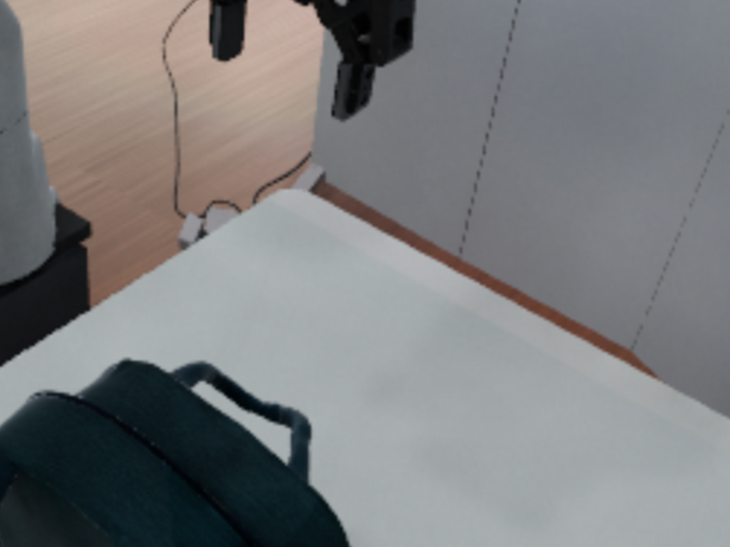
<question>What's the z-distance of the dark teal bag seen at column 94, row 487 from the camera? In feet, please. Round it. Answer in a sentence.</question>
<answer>The range from the camera to the dark teal bag seen at column 94, row 487 is 2 ft.</answer>
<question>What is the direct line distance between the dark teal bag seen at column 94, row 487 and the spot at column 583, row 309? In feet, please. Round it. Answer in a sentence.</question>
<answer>Measured point to point, the dark teal bag seen at column 94, row 487 and the spot at column 583, row 309 are 5 ft apart.</answer>
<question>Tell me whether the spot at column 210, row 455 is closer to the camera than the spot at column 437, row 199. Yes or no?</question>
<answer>Yes</answer>
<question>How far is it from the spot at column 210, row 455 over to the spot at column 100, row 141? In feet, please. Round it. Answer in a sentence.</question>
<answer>The estimated distance from the spot at column 100, row 141 to the spot at column 210, row 455 is 6 ft.</answer>
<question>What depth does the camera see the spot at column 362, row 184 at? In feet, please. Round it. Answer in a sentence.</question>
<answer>Relative to the camera, the spot at column 362, row 184 sits at a depth of 8 ft.</answer>
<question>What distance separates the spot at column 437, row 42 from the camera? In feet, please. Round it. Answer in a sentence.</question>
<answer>The spot at column 437, row 42 is at a depth of 7 ft.</answer>
